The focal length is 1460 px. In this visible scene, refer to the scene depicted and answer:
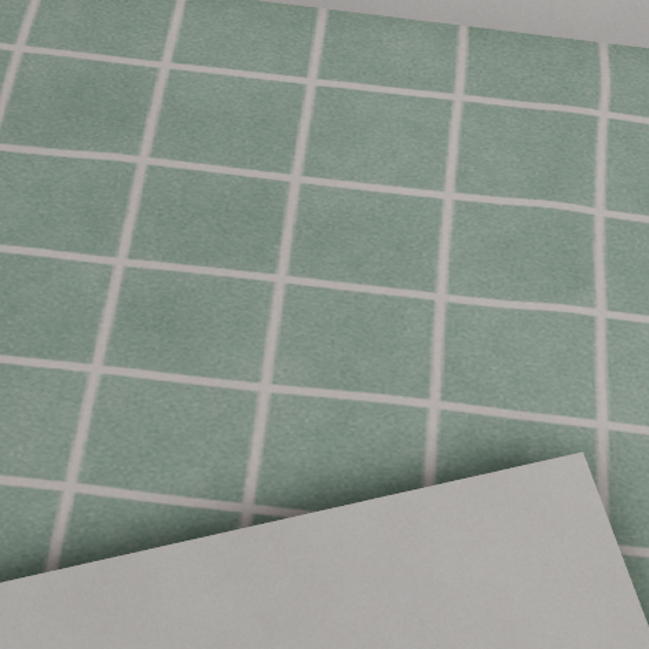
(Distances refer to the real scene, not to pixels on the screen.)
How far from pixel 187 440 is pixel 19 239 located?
0.085m

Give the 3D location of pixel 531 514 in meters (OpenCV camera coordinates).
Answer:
(0.052, 0.048, 0.361)

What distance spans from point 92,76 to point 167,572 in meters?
0.188

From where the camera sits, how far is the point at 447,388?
16.06 inches

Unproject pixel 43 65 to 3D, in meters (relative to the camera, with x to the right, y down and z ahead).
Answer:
(-0.089, -0.082, 0.472)

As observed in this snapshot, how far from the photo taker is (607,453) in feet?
1.306

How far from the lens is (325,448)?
39.4 cm

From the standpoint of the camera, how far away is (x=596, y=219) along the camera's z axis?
1.468 feet

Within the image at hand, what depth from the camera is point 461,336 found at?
41.9 cm

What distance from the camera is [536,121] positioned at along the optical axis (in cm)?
46.9

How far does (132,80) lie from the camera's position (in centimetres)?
47.0

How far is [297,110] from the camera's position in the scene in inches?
18.37

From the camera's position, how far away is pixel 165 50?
1.573ft

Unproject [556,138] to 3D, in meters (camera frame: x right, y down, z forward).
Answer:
(0.073, -0.059, 0.465)
